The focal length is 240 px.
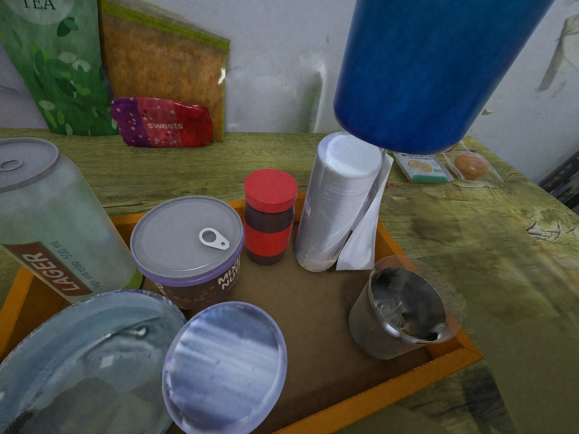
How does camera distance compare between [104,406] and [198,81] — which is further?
[198,81]

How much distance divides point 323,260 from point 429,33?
0.726 feet

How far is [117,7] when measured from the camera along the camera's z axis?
1.146 ft

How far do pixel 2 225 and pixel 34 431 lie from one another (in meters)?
0.143

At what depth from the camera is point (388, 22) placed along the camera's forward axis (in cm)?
12.9

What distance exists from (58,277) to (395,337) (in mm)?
271

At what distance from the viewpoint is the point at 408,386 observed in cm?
19.1

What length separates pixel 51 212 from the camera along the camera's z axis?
15.2 centimetres

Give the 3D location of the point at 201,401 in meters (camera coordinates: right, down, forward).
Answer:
(-0.032, 0.068, 0.088)

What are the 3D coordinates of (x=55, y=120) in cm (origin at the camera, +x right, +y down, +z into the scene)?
(-41.6, -17.2, 42.6)

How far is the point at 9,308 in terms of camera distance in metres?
0.193

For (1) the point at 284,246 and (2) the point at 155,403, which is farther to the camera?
(1) the point at 284,246

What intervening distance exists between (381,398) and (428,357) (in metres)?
0.105

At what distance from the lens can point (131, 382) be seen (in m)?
0.202

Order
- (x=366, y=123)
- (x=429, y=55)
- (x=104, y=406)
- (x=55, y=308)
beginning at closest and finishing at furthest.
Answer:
(x=429, y=55) → (x=366, y=123) → (x=104, y=406) → (x=55, y=308)

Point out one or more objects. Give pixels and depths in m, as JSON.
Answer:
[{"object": "white roll", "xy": [342, 188], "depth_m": 0.206}, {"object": "clear container", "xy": [418, 299], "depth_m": 0.236}, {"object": "purple red packet", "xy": [131, 112], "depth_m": 0.393}, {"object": "white green biscuit pack", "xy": [431, 166], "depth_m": 0.478}]

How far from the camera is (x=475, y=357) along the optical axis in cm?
21.2

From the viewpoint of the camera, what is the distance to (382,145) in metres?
0.167
